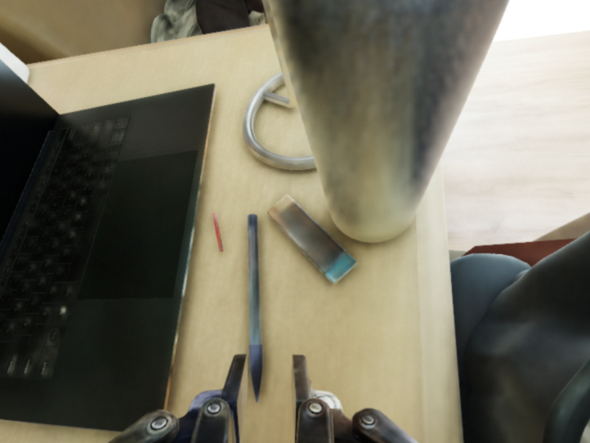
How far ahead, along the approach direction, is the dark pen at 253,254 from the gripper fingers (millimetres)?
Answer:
~99 millimetres
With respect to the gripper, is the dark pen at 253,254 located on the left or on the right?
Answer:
left
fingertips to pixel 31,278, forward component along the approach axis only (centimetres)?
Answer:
~14 centimetres
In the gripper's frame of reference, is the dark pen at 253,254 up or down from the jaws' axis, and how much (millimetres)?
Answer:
up 42 millimetres
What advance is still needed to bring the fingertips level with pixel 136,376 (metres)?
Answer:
~0.07 metres
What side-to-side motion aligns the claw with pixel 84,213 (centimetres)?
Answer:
left 20 centimetres
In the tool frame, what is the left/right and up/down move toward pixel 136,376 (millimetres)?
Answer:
left 106 millimetres, then down 47 millimetres
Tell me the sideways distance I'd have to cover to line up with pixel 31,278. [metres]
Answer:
left 0.24 metres
